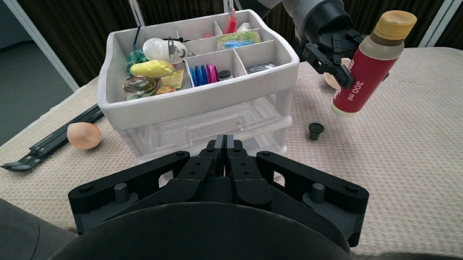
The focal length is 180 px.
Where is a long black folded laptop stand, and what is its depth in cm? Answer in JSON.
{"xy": [93, 112], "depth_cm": 53.0}
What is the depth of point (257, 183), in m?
0.067
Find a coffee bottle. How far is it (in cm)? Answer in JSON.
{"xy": [374, 52], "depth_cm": 24.9}
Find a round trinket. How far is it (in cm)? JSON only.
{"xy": [143, 89], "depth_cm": 20.1}
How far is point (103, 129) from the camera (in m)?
0.492
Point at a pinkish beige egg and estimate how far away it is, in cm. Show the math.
Location: (76, 132)
Edge pixels: (84, 122), (84, 149)
Span in the image = 149 - 122 = 27 px
Physical span: about 6.1 cm
Depth = focal length * physical span / span in the image = 180 * 6.1 / 27 = 40.7 cm
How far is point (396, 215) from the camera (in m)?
0.270
